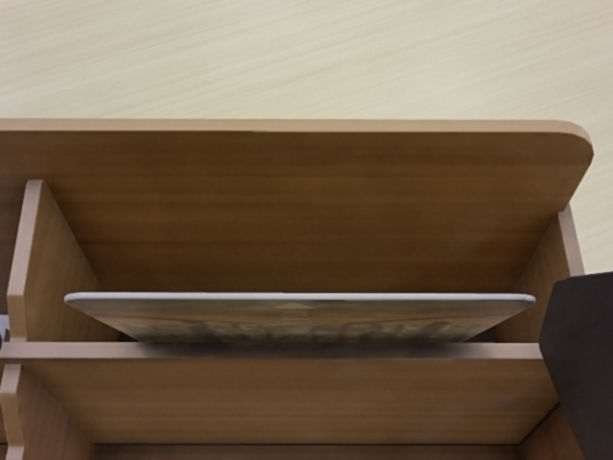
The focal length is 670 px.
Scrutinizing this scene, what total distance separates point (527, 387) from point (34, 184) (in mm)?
91

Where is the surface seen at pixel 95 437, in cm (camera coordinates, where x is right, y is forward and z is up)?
(-4.4, 14.0, -4.3)

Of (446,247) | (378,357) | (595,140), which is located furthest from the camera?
(595,140)

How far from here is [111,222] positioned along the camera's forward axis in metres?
0.128

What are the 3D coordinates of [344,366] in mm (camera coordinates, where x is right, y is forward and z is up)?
(6, 108, -22)

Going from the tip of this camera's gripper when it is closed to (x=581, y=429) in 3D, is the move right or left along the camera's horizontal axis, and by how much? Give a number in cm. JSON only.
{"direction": "right", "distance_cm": 3.7}

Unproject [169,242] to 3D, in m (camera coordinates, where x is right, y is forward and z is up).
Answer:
(-0.027, 0.134, -0.003)

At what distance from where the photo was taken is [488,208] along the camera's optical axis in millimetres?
124

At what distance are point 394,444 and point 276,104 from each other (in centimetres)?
16.6

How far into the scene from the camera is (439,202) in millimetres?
122

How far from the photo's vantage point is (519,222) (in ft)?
0.418

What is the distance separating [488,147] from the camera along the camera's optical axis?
0.109 m

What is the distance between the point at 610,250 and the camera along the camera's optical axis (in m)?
0.237

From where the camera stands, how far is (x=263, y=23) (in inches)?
11.89

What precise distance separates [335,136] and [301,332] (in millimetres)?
31

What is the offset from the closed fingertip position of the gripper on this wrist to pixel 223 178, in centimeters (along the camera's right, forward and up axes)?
(-0.9, 2.6, 1.9)

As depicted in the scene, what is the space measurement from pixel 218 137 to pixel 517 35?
23.0 cm

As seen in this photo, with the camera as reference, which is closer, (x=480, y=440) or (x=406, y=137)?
(x=406, y=137)

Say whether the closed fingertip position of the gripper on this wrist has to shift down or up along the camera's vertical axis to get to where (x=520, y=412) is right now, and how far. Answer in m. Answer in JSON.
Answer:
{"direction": "down", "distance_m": 0.024}

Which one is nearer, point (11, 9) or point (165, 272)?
point (165, 272)

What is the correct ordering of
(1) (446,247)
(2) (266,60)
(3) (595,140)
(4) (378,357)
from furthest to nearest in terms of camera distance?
(2) (266,60) → (3) (595,140) → (1) (446,247) → (4) (378,357)

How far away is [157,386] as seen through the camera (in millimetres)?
115

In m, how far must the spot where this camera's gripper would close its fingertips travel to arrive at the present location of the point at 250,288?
0.060

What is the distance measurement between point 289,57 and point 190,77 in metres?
0.043

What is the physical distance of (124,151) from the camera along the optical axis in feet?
0.361
